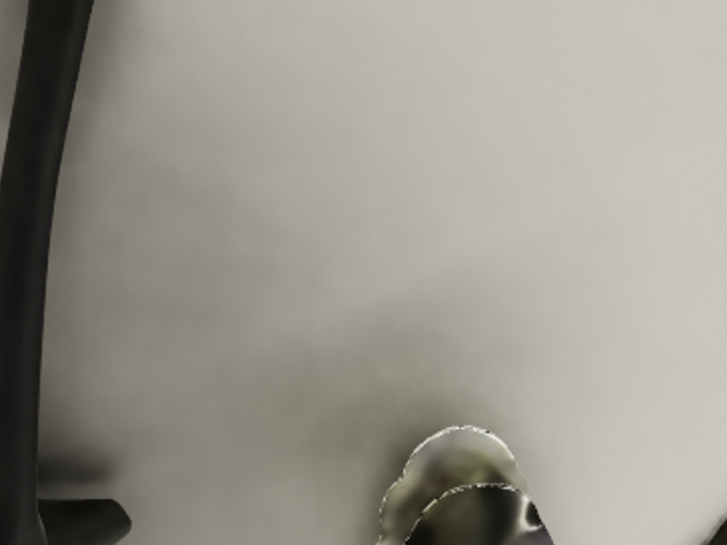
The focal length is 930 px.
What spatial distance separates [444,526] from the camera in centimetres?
17.9

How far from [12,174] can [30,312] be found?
2.3cm

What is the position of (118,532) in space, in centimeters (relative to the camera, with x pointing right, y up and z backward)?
(-5.2, -5.5, -19.3)

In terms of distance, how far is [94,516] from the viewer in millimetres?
192

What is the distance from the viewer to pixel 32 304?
155mm

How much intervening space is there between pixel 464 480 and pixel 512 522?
1.10 inches

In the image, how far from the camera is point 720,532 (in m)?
0.219

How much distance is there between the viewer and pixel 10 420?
161 mm

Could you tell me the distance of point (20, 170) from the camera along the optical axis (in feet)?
0.496

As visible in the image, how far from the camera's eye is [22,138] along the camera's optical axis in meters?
0.151

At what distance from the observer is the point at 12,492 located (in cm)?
16.5

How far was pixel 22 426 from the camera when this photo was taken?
0.529 ft

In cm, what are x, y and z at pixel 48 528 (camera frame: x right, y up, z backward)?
(-6.3, -5.1, -18.2)

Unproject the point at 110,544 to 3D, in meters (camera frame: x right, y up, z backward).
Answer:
(-0.053, -0.057, -0.192)

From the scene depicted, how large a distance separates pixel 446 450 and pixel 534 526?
0.085 feet
